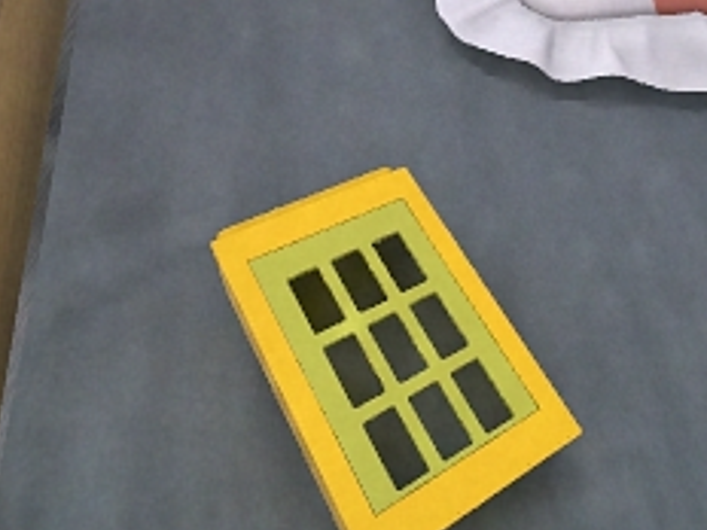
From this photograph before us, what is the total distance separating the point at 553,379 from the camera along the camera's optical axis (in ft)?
0.67

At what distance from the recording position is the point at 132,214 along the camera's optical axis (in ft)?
0.74

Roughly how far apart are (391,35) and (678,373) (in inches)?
7.50

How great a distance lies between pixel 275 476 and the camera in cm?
18.7

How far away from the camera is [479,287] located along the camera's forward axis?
0.18m

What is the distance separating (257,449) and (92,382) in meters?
0.05

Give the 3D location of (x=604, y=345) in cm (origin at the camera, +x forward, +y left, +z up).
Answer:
(21.0, -9.1, -2.9)

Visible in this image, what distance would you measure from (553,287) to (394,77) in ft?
0.39

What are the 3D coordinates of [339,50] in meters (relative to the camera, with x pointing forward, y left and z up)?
(0.269, 0.005, 0.097)

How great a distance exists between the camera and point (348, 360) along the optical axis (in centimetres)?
20.5

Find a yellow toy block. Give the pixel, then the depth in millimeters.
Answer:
(330, 233), 182 millimeters

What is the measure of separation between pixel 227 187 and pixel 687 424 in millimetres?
183

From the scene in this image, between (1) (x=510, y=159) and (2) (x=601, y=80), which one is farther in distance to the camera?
(2) (x=601, y=80)

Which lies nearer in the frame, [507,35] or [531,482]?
[531,482]

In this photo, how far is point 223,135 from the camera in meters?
0.25

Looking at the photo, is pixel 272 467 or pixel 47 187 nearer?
pixel 272 467

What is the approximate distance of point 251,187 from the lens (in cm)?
23.6

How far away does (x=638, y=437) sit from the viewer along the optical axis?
0.19 metres
